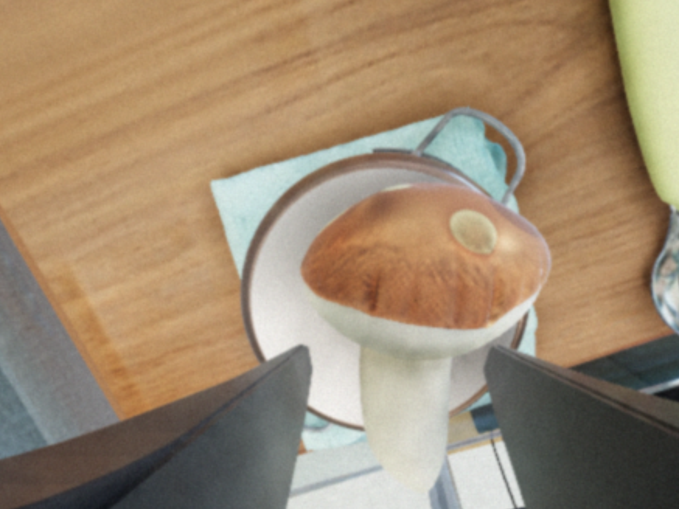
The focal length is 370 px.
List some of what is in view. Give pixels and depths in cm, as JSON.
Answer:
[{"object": "spoon", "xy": [676, 76], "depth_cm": 11.0}]

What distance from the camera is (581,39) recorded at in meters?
0.125

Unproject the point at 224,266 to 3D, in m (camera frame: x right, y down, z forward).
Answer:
(-0.044, 0.006, 0.150)

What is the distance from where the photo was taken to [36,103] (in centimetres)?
14.8

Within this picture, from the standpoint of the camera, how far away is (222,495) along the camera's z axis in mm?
47

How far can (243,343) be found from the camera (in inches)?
6.06

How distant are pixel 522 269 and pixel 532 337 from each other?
9.0 centimetres

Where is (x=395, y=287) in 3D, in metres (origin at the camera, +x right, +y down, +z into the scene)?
(0.010, 0.006, 0.062)

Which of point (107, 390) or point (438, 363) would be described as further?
point (107, 390)

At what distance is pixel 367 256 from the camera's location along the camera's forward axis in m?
0.064

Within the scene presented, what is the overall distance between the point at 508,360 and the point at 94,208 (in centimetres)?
15.6

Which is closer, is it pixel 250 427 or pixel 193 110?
pixel 250 427

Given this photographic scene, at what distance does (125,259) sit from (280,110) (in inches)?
3.31

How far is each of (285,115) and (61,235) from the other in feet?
0.325

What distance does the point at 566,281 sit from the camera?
0.137 meters

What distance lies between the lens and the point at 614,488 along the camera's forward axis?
46 mm

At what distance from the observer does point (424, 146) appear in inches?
4.83

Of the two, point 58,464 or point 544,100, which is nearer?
point 58,464
